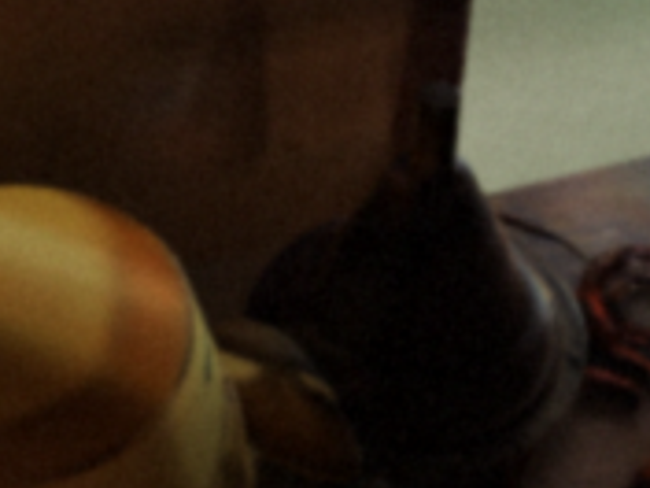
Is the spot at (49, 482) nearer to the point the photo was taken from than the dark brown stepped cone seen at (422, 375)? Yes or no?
yes

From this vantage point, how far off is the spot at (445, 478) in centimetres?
71

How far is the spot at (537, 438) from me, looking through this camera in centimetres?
73

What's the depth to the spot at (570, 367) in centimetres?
76

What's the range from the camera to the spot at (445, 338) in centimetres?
70

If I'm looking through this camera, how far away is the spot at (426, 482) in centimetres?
72

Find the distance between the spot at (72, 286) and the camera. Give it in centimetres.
62

